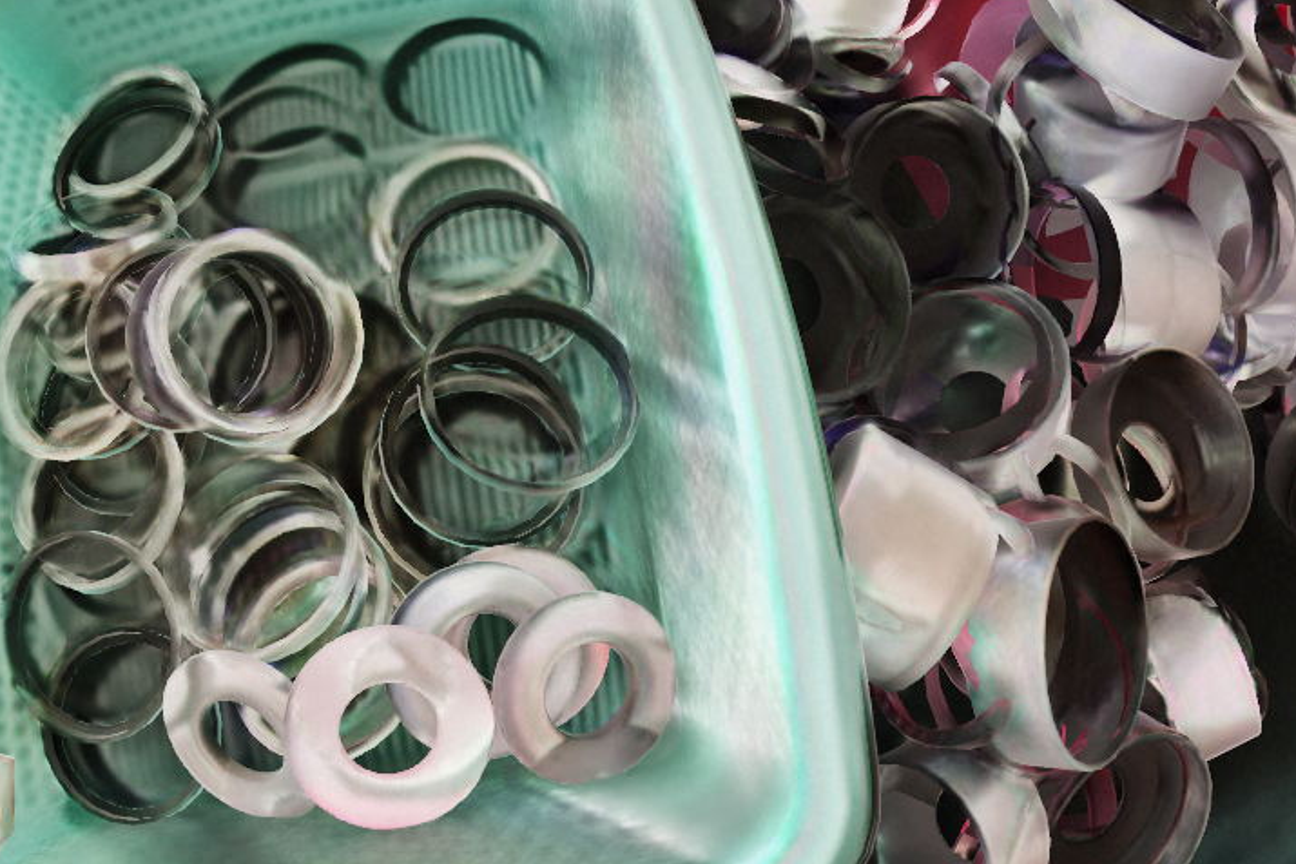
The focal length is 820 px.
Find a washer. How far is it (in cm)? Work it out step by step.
Pixel: (522, 734)
Endpoints: (540, 775), (628, 599)
Size in the image = sqrt((628 - 540)**2 + (775 - 599)**2) = 197 px
Actual size ~ 5.7 cm
Distance from the camera = focal length * actual size / size in the image = 820 * 5.7 / 197 = 23.7 cm
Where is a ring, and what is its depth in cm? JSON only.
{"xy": [91, 422], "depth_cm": 25.4}
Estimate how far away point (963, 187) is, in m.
0.247
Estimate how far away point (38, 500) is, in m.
0.253
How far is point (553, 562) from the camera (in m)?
0.243
